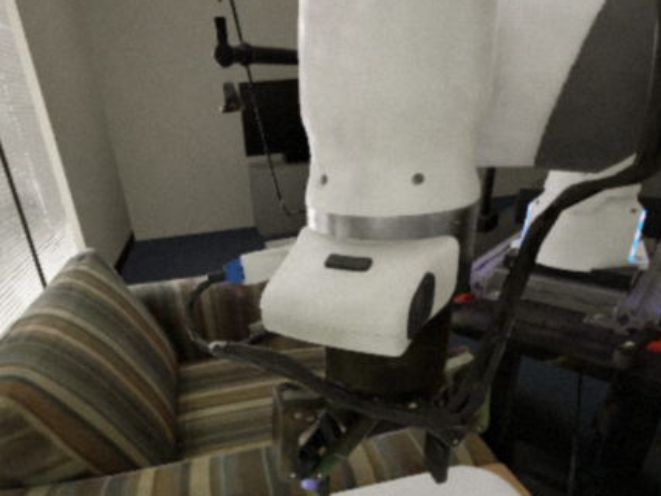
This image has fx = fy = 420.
Estimate how far the spot at pixel (x=246, y=456) lies from the spot at pixel (x=352, y=258) in the physical scene. (in metres) Roughly is fine. Format: JSON
Answer:
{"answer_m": 0.45}
How far into the scene is the spot at pixel (x=479, y=306), counting from the camera in metres? Roughly is fine. Format: JSON
Answer:
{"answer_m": 0.69}
Length of the straight line joining the spot at pixel (x=273, y=299) and the spot at pixel (x=479, y=306) in metres? Roughly is fine. Format: JSON
Answer:
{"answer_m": 0.58}
camera to the spot at pixel (x=352, y=258) distance pls
(in metres) Roughly is fine. Format: JSON
Answer:
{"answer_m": 0.19}
Can you tell how far the spot at pixel (x=273, y=299) is from the camera in metres? Roughly is fine. Format: JSON
Answer:
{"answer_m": 0.18}
Camera-to-spot at pixel (x=443, y=320) range in metres? Roughly is fine. Format: JSON
Answer:
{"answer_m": 0.23}
